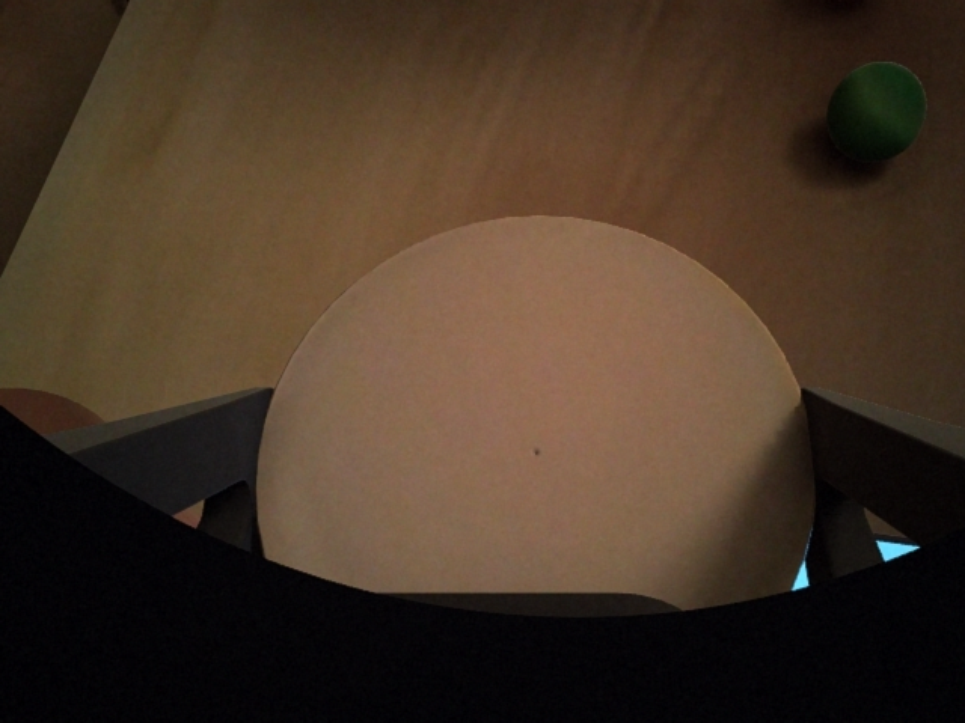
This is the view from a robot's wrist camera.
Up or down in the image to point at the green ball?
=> up
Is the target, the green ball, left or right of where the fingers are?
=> right
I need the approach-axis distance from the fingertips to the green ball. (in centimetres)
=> 16.2 centimeters
